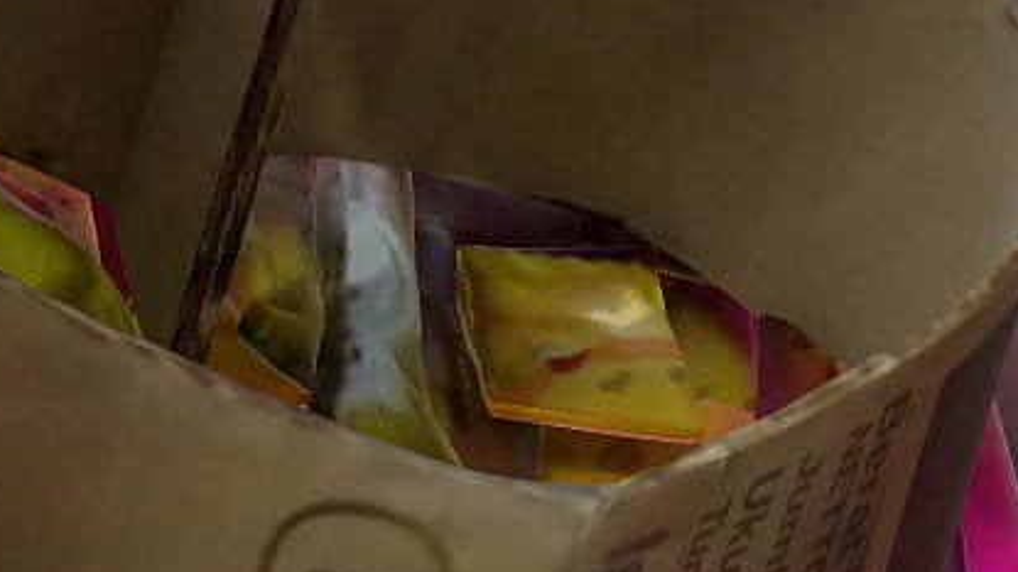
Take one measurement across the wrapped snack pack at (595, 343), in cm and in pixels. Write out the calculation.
True size ≈ 2.7 cm
Edges: (466, 343), (677, 343)
Size in the image = 677 - 466 = 211 px
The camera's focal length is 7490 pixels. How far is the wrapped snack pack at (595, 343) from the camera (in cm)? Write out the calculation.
Depth = focal length * true size / size in the image = 7490 * 2.7 / 211 = 95.8 cm
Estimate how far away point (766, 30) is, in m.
0.963
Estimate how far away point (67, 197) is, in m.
1.028
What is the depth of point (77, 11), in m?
0.955
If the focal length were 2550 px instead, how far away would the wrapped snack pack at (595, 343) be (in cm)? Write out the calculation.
Depth = focal length * true size / size in the image = 2550 * 2.7 / 211 = 32.6 cm
